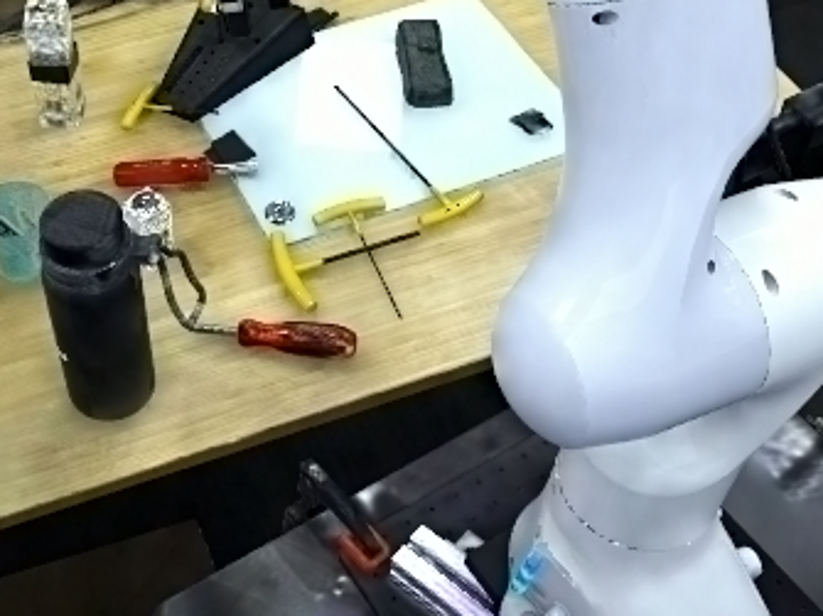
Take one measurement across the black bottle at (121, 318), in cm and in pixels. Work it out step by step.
True size: about 13.1 cm
Edge pixels: (54, 333), (205, 300)
Size in pixels = sqrt((205 - 54)^2 + (333 - 300)^2) = 155 px
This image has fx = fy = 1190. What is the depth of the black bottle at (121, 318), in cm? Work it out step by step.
Distance from the camera = focal length * true size / size in pixels = 1190 * 13.1 / 155 = 100.6 cm
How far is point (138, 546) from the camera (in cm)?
161.8
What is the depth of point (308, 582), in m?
1.009
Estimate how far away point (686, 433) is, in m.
0.740
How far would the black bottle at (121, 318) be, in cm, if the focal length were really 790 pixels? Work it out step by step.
Distance from the camera = focal length * true size / size in pixels = 790 * 13.1 / 155 = 66.8 cm
